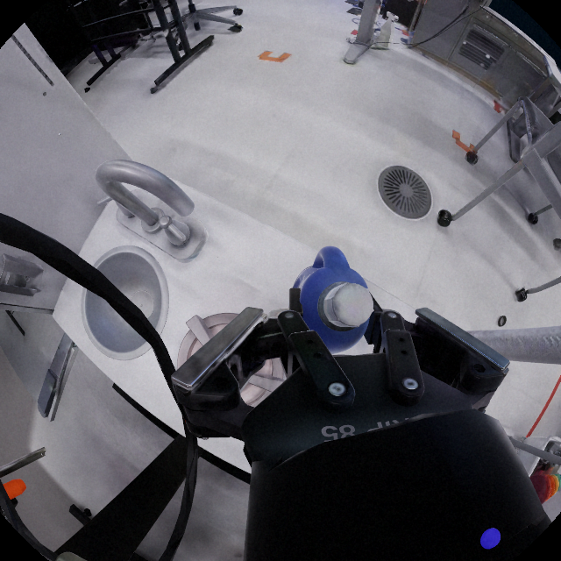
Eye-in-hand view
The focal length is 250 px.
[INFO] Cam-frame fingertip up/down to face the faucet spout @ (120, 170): up
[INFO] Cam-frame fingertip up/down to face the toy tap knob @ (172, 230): up
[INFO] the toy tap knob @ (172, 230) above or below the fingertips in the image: above
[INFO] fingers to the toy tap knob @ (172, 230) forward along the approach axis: 9.7 cm
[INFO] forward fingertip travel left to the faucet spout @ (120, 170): 1.8 cm
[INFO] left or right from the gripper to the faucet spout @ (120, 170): left
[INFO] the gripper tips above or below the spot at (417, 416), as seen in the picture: above
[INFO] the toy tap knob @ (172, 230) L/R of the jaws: left
